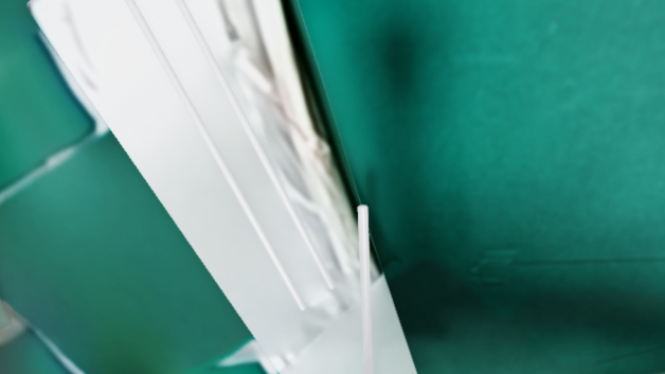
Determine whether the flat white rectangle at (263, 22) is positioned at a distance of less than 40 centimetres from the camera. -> Yes.
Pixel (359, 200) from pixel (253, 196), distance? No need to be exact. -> 7 centimetres.
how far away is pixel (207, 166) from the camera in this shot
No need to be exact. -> 23 centimetres.
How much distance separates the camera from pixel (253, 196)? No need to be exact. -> 23 centimetres.
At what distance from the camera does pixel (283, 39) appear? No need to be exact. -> 22 centimetres.
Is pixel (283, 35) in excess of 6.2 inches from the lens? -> Yes.
